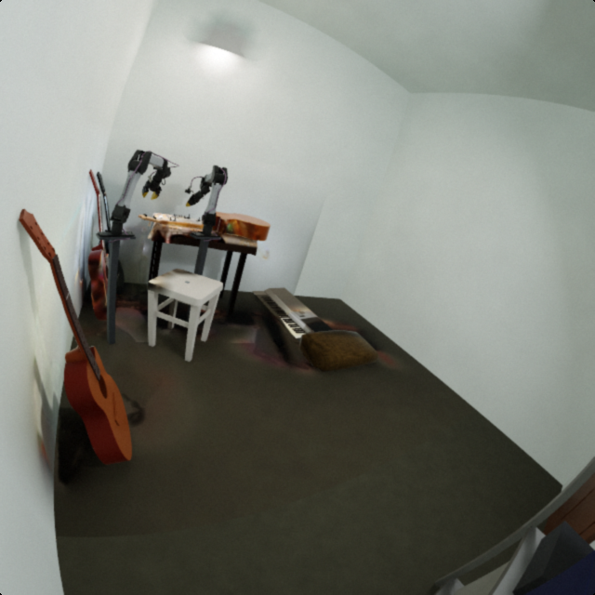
Which is the far one, the white stool @ (176, 289) or the electronic keyboard @ (292, 316)? Reply in plain English.
Of the white stool @ (176, 289) and the electronic keyboard @ (292, 316), the one farther from the camera is the electronic keyboard.

From the camera, how far is the orange acoustic guitar @ (227, 223)? Reply in plain English.
From the viewpoint of this photo, the orange acoustic guitar @ (227, 223) is 190 cm away.

From this vantage point, how far off is the brown woven block @ (337, 350)? Reply in plain English.
The estimated depth of the brown woven block @ (337, 350) from the camera is 210 cm.

